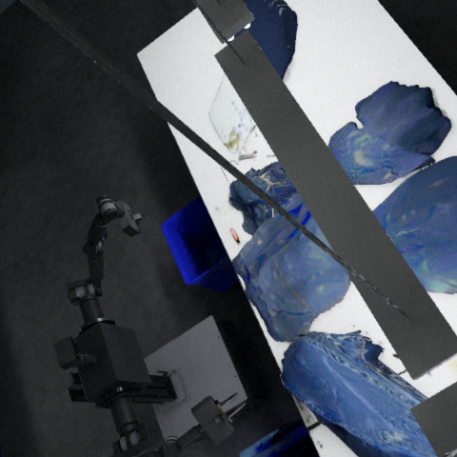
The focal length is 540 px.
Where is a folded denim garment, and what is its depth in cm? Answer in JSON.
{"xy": [377, 406], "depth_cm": 203.0}
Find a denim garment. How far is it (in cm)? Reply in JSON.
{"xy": [392, 120], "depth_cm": 244.8}
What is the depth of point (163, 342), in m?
3.656
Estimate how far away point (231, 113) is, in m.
2.862
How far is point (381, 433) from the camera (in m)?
1.975
